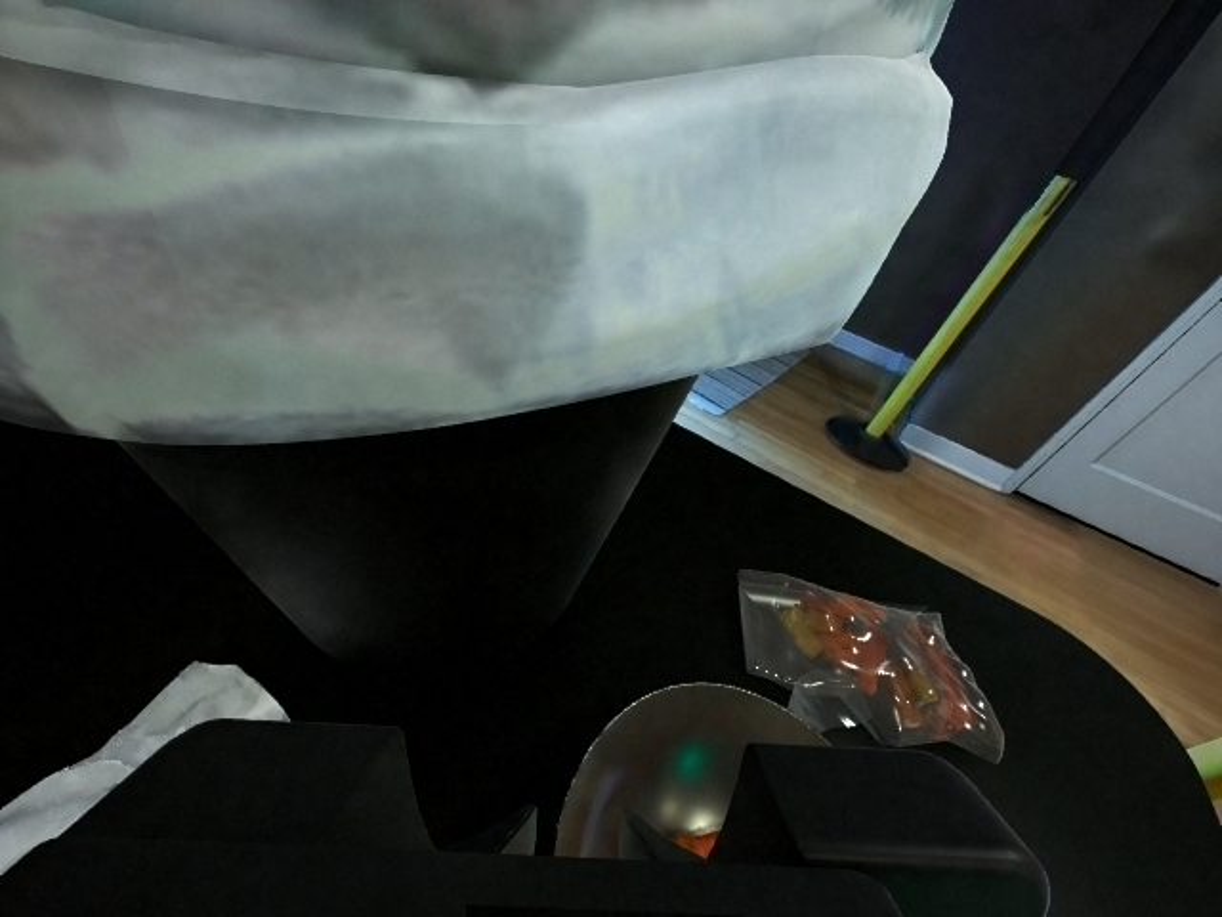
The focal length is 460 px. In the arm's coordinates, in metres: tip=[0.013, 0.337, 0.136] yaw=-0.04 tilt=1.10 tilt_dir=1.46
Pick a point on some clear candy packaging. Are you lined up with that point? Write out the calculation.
Clear candy packaging: pixel (841, 648)
Where the gripper would land if it went straight down: (561, 850)
Gap right in the picture ≈ 0.149 m
Gap up in the picture ≈ 0.098 m
Picture right, in the arm's axes = (cos(yaw), sin(yaw)) = (cos(-0.04), sin(-0.04)) = (0.999, -0.040)
Picture up, in the arm's axes = (-sin(yaw), cos(yaw)) = (0.040, 0.999)
Move = gap right × picture right + gap up × picture up = 0.149 × (0.999, -0.040) + 0.098 × (0.040, 0.999) = (0.153, 0.092) m
Goal = tip + move = (0.013, 0.337) + (0.153, 0.092) = (0.166, 0.429) m
Distance to move = √(0.153² + 0.092²) = 0.179 m
Lined up (within 0.02 m)? 0.179 ≥ 0.02, so no
